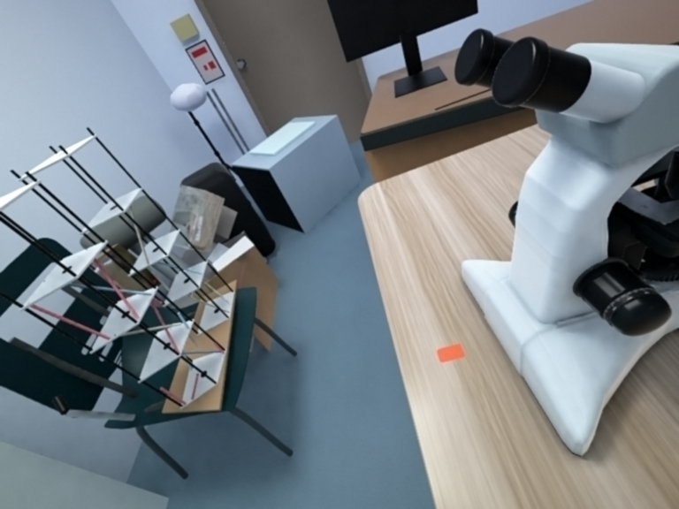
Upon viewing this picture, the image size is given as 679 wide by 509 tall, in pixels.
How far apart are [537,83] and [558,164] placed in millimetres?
122

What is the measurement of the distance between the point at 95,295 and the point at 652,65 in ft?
4.320

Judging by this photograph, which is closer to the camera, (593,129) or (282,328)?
(593,129)

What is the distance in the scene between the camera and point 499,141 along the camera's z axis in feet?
2.483

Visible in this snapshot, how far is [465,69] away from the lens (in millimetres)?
228

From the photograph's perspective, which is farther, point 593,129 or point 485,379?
point 485,379

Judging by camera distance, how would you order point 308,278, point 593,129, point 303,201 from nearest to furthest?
point 593,129 < point 308,278 < point 303,201

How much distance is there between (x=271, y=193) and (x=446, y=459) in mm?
1856

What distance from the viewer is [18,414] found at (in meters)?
1.045

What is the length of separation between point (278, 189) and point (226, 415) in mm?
1211

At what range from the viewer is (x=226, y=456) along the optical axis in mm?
1224

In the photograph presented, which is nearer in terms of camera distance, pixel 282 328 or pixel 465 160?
pixel 465 160

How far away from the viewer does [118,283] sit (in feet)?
4.270

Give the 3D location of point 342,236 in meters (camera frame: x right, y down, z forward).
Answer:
(0.019, -0.111, 1.967)

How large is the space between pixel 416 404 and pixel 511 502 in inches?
4.99

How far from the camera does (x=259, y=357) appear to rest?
59.70 inches

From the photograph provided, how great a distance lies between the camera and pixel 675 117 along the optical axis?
0.197m

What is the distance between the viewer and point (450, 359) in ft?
1.403

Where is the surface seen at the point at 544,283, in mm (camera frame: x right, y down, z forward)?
(197, 28, 309)

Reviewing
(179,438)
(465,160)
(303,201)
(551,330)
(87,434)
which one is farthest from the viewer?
(303,201)

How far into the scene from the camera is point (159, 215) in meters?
1.492

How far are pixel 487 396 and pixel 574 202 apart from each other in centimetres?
24.7

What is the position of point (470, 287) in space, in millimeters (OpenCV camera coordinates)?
(195, 49, 477)
